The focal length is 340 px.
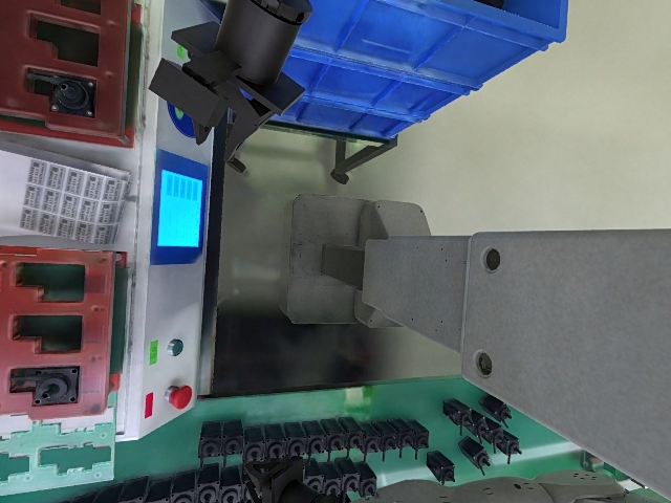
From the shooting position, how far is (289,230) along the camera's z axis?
1.295 metres

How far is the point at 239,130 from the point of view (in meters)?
0.311

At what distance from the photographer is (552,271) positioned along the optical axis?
312 mm

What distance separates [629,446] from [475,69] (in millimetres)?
608

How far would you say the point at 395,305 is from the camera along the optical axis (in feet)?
2.314

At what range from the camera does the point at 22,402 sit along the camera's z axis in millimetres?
391

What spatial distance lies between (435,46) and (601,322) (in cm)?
47.9

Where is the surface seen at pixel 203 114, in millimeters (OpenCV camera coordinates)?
(-89, -93, 228)

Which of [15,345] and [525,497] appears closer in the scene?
[15,345]

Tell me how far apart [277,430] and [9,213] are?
0.604m

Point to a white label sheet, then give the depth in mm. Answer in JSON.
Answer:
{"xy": [77, 201], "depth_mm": 455}

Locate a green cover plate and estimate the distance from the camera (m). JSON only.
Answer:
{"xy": [23, 480], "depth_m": 0.485}

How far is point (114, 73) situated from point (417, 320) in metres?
0.582

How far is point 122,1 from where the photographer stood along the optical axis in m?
0.407

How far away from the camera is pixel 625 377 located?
0.251 meters

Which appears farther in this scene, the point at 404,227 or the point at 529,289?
the point at 404,227

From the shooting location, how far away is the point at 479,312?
39.5cm

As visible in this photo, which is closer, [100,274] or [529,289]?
[529,289]

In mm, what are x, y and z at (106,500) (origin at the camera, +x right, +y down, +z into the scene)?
(-420, 456, 619)
